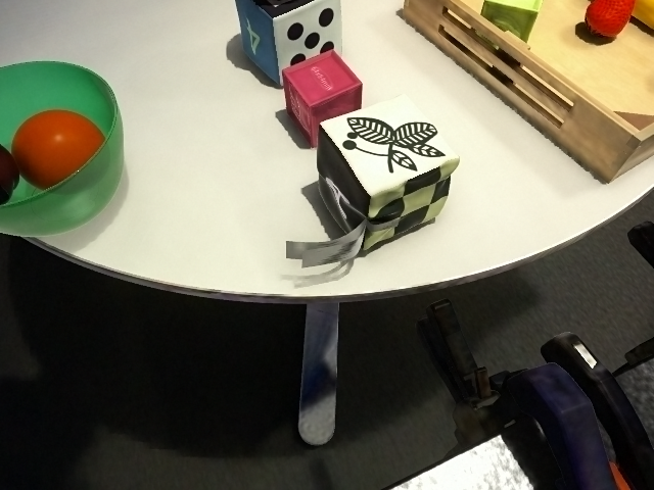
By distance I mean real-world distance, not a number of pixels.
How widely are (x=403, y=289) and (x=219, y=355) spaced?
83.4 centimetres

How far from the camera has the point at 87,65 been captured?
1.679 ft

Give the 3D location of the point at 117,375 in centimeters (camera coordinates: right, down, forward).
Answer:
(-48.6, 30.1, 108.6)

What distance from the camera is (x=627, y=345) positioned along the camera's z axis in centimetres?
109.9

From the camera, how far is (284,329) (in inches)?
44.76

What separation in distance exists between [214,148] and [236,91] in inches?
3.17

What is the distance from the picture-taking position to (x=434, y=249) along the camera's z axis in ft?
1.258

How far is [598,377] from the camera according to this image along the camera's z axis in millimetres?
248

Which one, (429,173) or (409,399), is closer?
(429,173)

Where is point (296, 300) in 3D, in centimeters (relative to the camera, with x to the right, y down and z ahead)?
(-2.4, 4.4, 36.9)

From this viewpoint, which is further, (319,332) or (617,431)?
(319,332)

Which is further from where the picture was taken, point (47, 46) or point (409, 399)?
point (409, 399)

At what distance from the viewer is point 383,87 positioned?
486 millimetres

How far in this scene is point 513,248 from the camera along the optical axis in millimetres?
383

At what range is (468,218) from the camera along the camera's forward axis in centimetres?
39.9

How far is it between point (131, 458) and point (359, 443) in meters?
0.483

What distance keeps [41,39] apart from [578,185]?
0.592 meters

